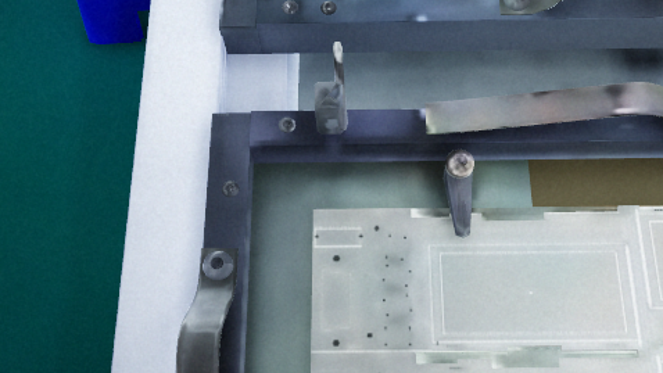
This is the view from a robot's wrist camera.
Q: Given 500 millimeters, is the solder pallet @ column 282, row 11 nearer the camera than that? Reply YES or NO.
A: YES
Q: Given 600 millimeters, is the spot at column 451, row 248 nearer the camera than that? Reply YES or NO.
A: YES
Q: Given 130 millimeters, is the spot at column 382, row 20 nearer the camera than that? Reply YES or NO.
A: NO
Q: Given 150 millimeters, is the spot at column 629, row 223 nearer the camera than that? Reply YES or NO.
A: NO
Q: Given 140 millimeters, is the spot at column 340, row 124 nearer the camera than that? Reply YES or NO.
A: NO
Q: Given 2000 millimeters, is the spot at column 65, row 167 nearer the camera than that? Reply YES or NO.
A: YES
